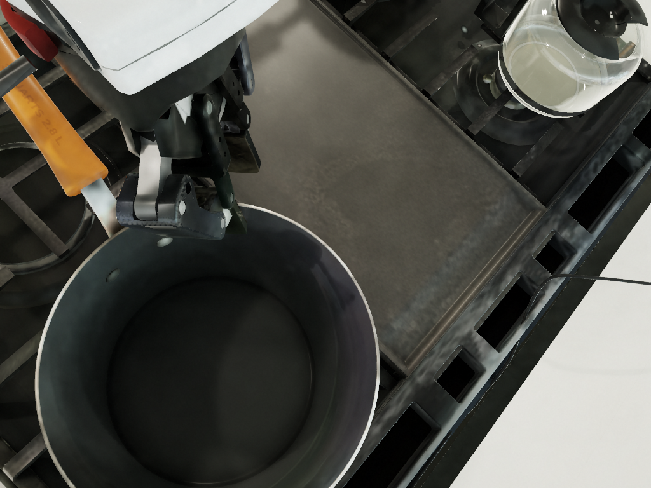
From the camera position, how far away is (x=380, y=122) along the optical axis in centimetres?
54.6

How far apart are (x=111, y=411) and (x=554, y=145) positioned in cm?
53.9

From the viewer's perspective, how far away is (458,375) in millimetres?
498

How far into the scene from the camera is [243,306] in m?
0.454

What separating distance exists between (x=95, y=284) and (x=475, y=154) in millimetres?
385

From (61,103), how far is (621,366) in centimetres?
60.9

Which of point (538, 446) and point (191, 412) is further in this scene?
point (538, 446)

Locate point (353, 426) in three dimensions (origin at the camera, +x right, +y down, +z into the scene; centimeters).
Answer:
(1.7, 10.9, 33.0)

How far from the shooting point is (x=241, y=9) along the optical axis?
0.428 ft

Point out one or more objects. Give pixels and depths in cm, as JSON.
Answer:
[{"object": "black stove grate", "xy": [36, 227], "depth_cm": 44.4}, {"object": "thin black power cable", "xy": [632, 281], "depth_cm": 49.9}, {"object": "glass coffee carafe", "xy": [550, 76], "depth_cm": 52.1}]

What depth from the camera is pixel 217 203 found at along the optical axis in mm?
283

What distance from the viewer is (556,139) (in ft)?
2.108

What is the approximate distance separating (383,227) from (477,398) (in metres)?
0.174

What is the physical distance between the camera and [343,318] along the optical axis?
36.9cm

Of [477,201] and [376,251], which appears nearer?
[376,251]

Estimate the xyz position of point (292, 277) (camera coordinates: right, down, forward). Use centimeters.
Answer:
(-2.5, 2.5, 41.0)

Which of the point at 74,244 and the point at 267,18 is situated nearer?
the point at 74,244

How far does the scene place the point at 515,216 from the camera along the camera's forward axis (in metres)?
0.547
